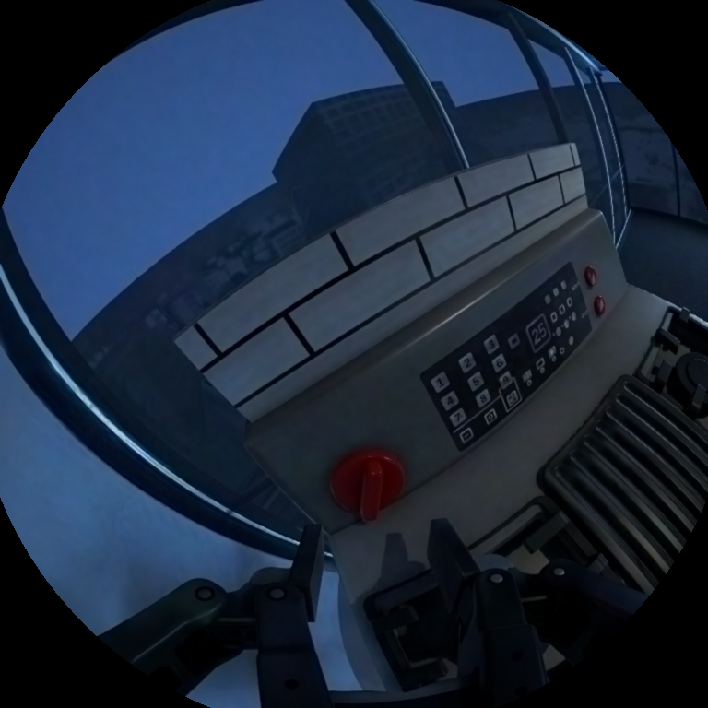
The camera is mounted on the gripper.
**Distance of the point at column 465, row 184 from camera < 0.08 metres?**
no

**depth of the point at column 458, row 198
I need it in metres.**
0.124

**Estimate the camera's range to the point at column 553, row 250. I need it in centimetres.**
14.1

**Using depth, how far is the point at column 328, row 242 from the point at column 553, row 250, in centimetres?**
16.0

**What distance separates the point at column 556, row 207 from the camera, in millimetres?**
147

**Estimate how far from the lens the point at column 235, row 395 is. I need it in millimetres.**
136

